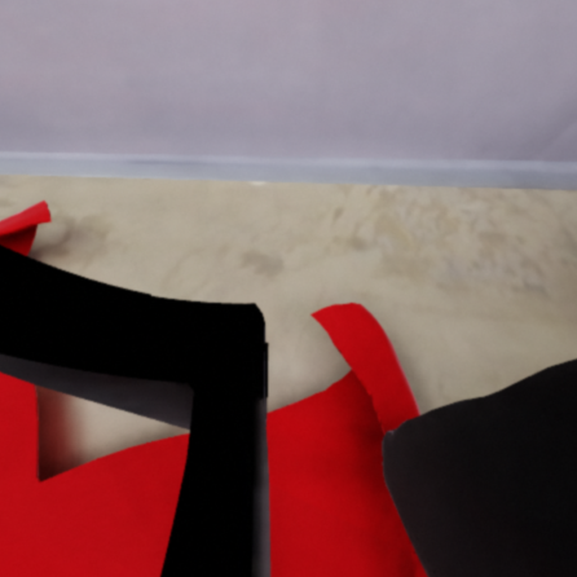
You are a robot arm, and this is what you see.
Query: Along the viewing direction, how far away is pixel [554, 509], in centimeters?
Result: 3.4
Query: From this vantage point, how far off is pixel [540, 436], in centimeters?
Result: 3.5
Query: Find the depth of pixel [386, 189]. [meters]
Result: 0.203
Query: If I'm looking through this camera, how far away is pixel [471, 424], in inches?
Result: 1.7
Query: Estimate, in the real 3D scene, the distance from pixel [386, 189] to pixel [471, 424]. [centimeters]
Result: 18.5
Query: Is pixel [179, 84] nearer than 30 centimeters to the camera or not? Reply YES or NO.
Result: YES.
